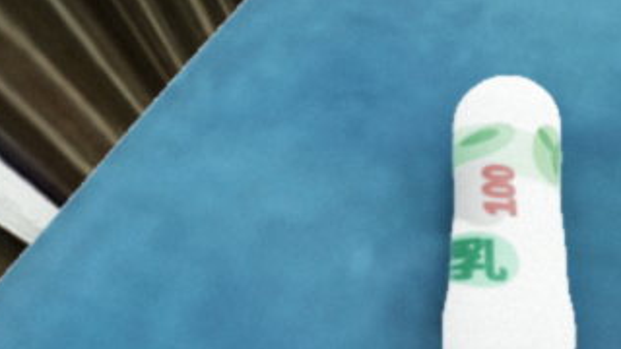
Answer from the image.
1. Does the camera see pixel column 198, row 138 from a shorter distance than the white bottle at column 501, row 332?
no
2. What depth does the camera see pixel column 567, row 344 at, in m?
roughly 0.114 m
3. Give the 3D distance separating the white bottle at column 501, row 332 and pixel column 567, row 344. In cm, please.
roughly 1.8 cm
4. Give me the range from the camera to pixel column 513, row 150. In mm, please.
roughly 146 mm
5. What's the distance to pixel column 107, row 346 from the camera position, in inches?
roughly 7.2 in
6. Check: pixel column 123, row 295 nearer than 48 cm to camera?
yes
